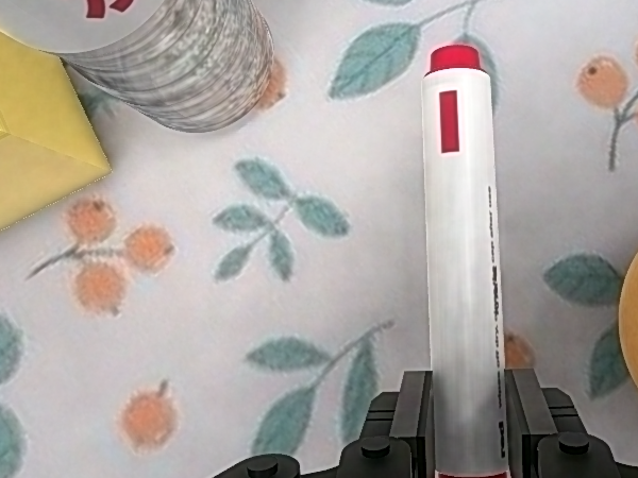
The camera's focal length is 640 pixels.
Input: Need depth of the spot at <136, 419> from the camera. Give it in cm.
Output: ~28.3 cm.
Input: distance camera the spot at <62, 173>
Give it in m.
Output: ~0.279 m.
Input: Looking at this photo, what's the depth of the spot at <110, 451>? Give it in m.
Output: ~0.284 m.
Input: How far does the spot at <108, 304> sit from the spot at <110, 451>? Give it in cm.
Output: ~6.1 cm.
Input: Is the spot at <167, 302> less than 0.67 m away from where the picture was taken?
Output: Yes.
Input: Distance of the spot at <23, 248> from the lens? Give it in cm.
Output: ~30.2 cm.
